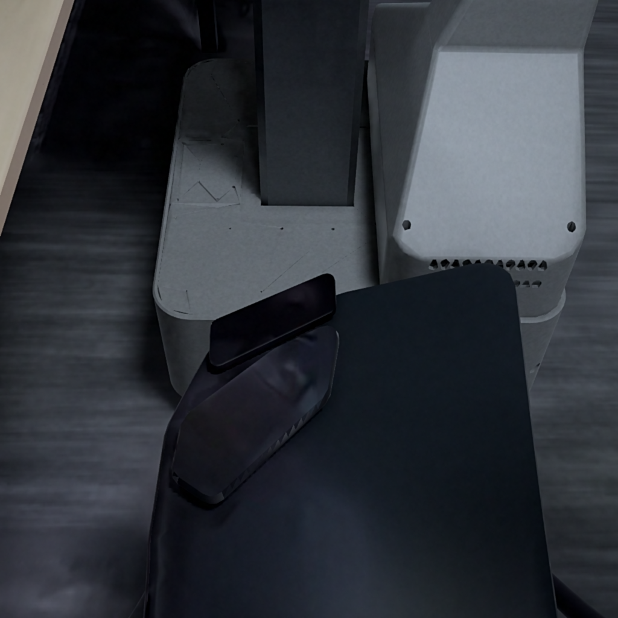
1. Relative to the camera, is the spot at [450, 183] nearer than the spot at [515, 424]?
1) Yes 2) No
2
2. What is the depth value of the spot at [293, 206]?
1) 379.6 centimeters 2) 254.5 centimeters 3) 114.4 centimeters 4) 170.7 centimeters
3
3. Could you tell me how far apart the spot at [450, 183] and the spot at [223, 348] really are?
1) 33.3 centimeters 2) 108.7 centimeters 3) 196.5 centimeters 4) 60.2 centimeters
1
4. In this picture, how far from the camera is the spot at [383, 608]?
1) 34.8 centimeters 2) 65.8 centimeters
2
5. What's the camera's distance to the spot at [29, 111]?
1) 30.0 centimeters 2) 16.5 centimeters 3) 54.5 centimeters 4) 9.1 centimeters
3
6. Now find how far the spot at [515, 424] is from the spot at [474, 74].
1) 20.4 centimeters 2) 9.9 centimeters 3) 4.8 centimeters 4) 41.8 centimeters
4
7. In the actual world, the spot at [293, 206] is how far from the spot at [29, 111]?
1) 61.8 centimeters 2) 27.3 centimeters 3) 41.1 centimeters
1
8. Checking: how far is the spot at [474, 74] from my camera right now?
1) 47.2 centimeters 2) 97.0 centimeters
2
